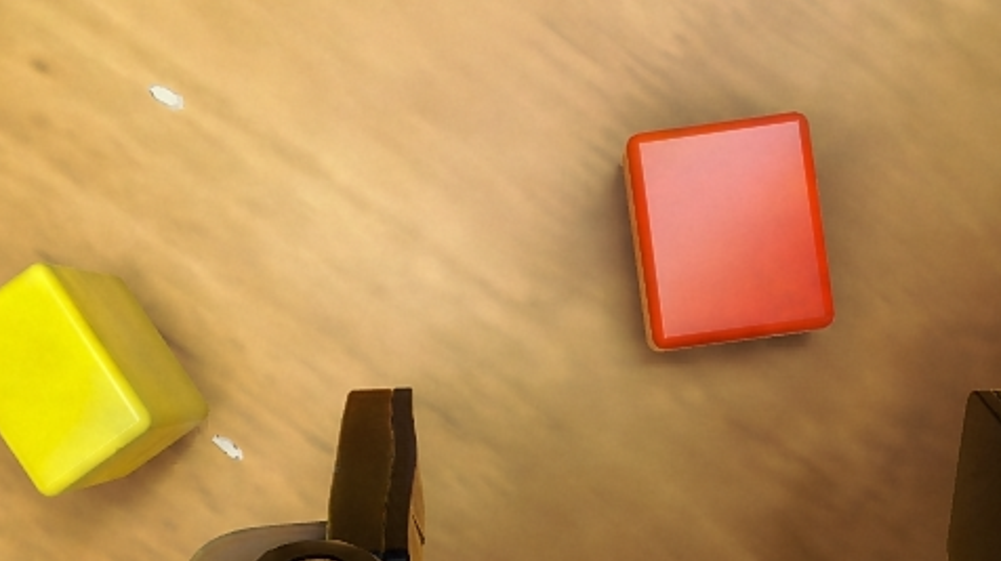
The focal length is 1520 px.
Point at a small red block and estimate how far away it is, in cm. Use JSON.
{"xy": [720, 251], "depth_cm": 22.9}
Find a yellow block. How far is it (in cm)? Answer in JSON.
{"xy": [36, 333], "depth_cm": 21.0}
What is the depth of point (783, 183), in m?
0.229
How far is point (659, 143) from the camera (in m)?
0.229
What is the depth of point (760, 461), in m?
0.246
